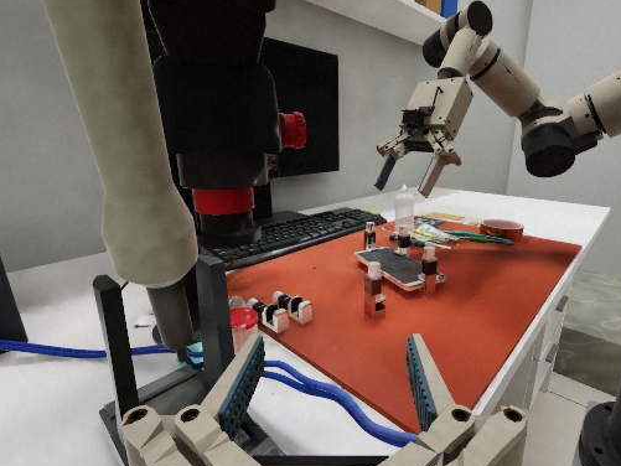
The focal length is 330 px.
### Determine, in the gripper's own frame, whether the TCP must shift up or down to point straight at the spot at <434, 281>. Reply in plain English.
Shift down.

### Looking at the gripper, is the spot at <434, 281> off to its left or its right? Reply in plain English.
It's right for the spot at <434, 281>.

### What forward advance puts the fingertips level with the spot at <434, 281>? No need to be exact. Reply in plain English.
10 in ahead.

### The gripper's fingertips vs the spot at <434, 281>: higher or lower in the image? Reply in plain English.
In the image, the gripper's fingertips appear lower than the spot at <434, 281>.

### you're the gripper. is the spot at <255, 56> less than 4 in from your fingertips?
Nope

